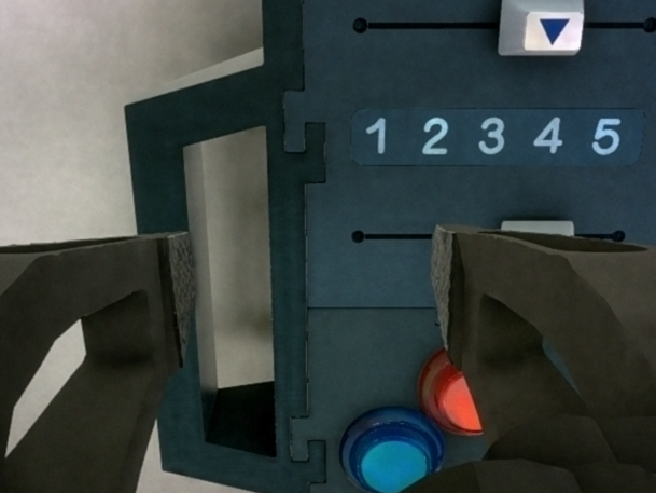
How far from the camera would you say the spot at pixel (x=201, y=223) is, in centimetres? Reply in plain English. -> Roughly 22.4 centimeters.
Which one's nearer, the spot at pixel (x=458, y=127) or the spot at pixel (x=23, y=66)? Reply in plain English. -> Going with the spot at pixel (x=458, y=127).
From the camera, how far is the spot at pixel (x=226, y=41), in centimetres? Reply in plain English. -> That's 26.6 centimeters.
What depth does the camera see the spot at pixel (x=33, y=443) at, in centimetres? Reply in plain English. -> Roughly 10.5 centimeters from the viewpoint.
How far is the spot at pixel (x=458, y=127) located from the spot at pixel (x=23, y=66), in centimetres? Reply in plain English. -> Roughly 17.0 centimeters.
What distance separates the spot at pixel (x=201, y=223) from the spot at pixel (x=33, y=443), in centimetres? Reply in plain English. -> Best guess: 12.4 centimeters.
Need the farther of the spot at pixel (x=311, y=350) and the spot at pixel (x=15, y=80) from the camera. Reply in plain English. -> I'd go with the spot at pixel (x=15, y=80).
